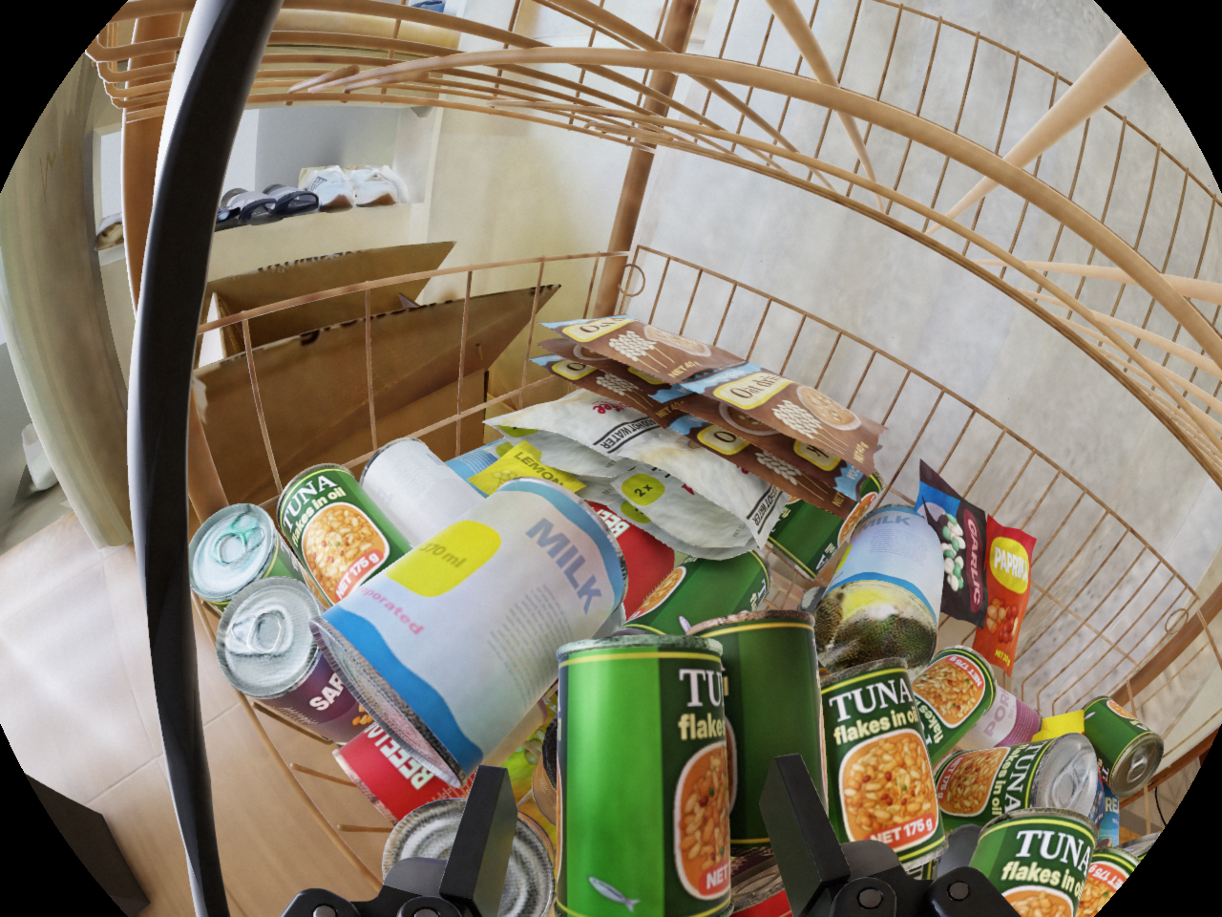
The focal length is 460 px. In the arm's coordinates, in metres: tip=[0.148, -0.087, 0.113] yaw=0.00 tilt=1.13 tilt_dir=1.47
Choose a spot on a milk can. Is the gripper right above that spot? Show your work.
Milk can: at (466, 607)
Spot straight below the gripper: (601, 811)
Offset right in the image: about -0.051 m
Offset up in the image: about 0.046 m
Image right, in the arm's axes = (cos(yaw), sin(yaw)) = (cos(0.00), sin(0.00)) = (1.000, 0.000)
Image up, in the arm's axes = (-sin(yaw), cos(yaw)) = (0.000, 1.000)
Move = offset right * image right + offset up * image up = -0.051 * (1.000, 0.000) + 0.046 * (0.000, 1.000) = (-0.051, 0.046) m
New position = tip + move = (0.148, -0.087) + (-0.051, 0.046) = (0.097, -0.041) m
Length of the move = sqrt((-0.051)^2 + 0.046^2) = 0.069 m
Lined up (within 0.02 m)? 0.069 >= 0.02, so no
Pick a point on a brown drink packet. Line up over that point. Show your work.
Brown drink packet: at (635, 352)
Spot straight below the gripper: (601, 811)
Offset right in the image: about 0.004 m
Offset up in the image: about 0.228 m
Image right, in the arm's axes = (cos(yaw), sin(yaw)) = (cos(0.00), sin(0.00)) = (1.000, 0.000)
Image up, in the arm's axes = (-sin(yaw), cos(yaw)) = (0.000, 1.000)
Move = offset right * image right + offset up * image up = 0.004 * (1.000, 0.000) + 0.228 * (0.000, 1.000) = (0.004, 0.228) m
New position = tip + move = (0.148, -0.087) + (0.004, 0.228) = (0.152, 0.141) m
Length of the move = sqrt(0.004^2 + 0.228^2) = 0.228 m
Lined up before moving (within 0.02 m)? 0.228 >= 0.02, so no
